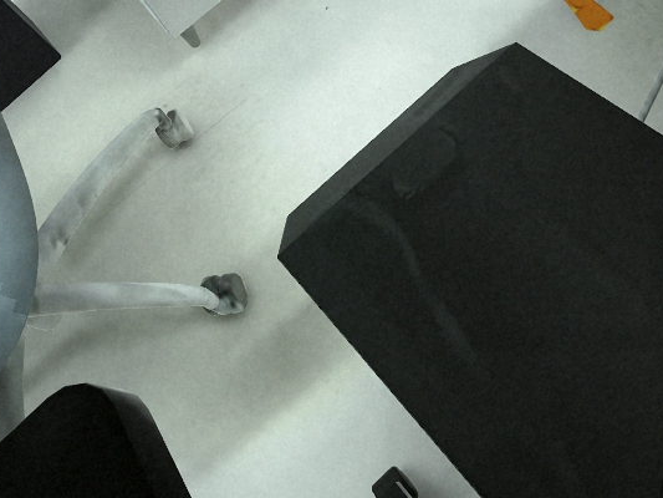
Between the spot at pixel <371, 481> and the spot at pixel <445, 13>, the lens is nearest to the spot at pixel <371, 481>.
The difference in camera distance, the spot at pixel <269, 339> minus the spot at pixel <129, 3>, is -15.8 inches.
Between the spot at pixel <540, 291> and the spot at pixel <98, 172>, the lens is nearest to the spot at pixel <540, 291>.
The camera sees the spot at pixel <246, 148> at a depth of 39.5 inches.
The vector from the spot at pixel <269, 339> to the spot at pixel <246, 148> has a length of 14.9 inches.
